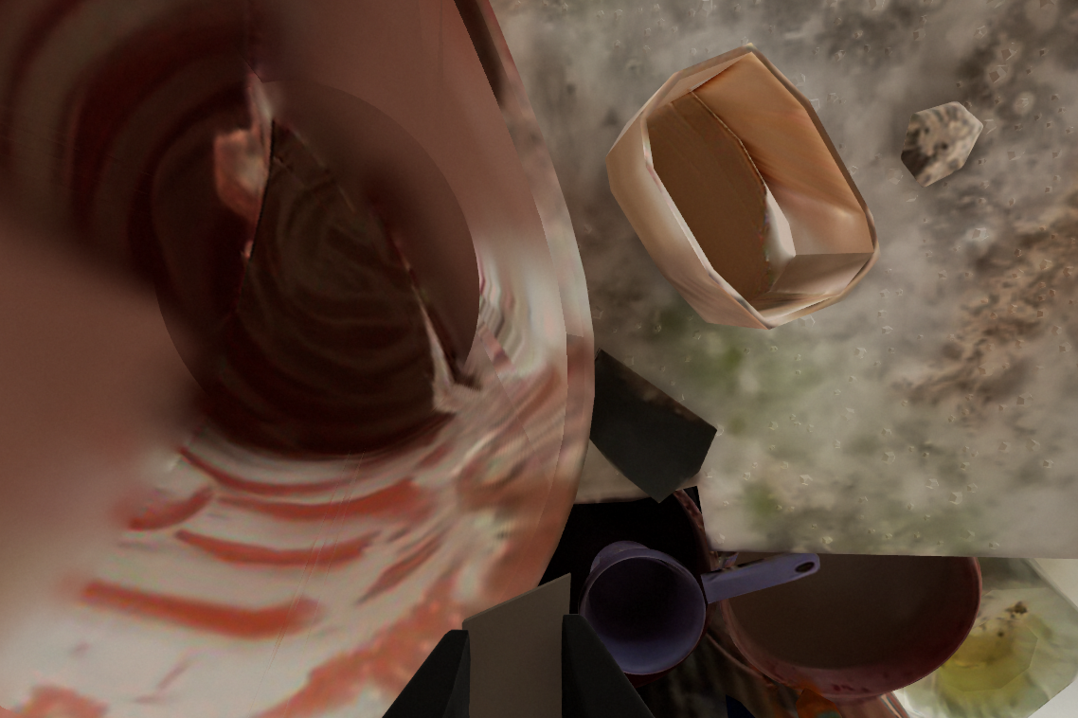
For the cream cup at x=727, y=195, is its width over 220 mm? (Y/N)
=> N.
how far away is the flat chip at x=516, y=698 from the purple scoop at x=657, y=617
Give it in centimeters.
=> Best guess: 70.0 cm.
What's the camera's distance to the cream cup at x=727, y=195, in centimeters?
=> I'd estimate 26.4 cm.
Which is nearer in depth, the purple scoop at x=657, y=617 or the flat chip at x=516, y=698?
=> It looks like the flat chip is nearer.
